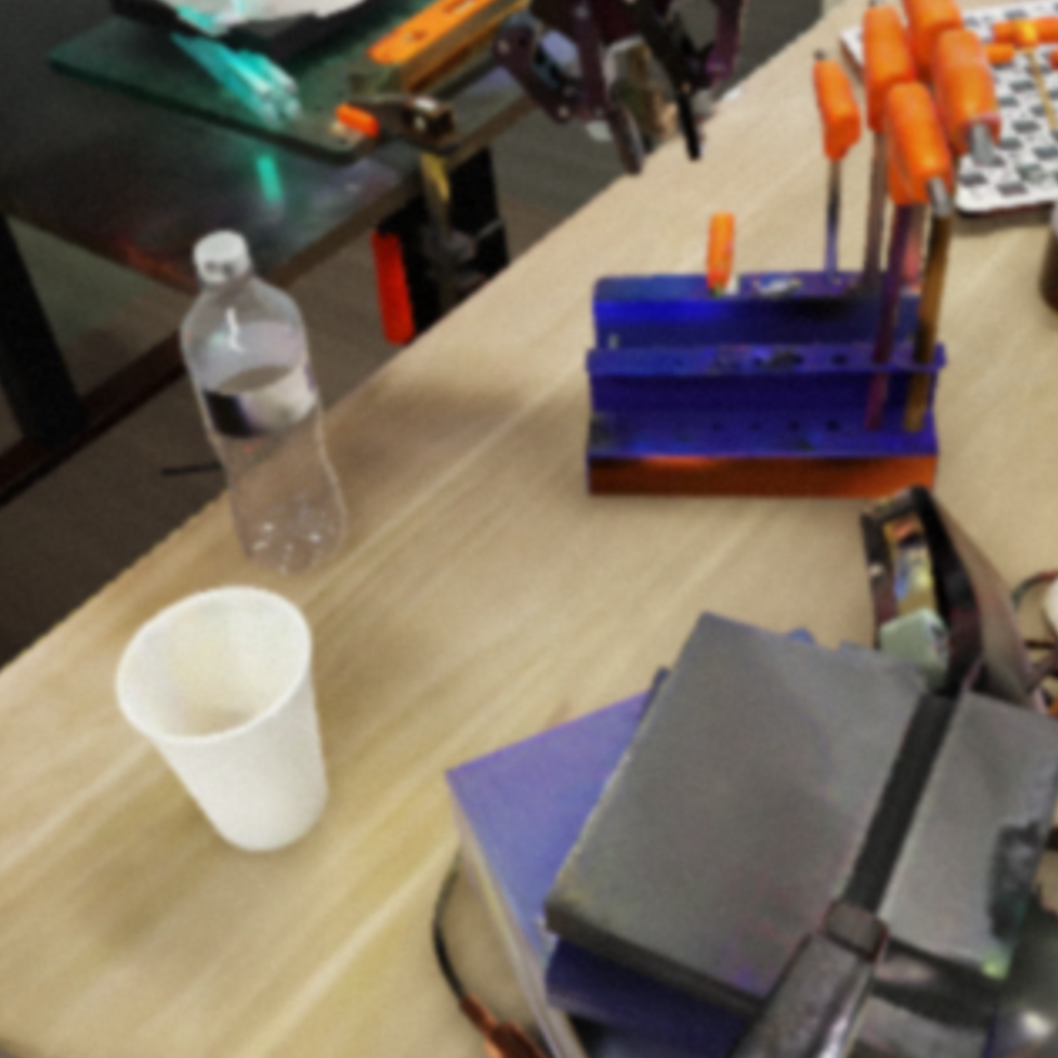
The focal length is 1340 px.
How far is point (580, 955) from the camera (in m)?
0.479
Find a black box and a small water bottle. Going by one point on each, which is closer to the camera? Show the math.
Black box: pixel (805, 801), depth: about 48.7 cm
Small water bottle: pixel (276, 513), depth: about 74.2 cm
Compare the depths: 48.7 < 74.2
Closer to the camera: black box
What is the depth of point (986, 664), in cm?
56.7
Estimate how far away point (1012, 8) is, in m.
1.110
